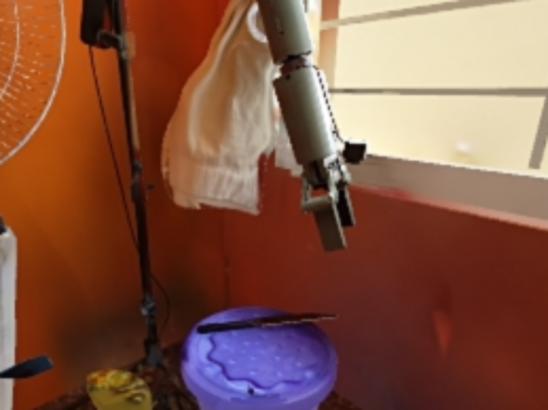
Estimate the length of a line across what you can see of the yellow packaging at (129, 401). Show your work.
Physical size ~ 9.6 cm
Edges: (93, 401), (152, 401)
Apparent size = 152 - 93 = 59 px
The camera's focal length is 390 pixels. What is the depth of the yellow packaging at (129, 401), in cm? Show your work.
Depth = focal length * physical size / apparent size = 390 * 9.6 / 59 = 63.5 cm
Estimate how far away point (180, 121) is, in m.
0.72
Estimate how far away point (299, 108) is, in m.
0.40
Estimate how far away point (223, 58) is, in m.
0.69
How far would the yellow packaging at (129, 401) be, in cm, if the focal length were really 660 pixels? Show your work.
Depth = focal length * physical size / apparent size = 660 * 9.6 / 59 = 107.4 cm
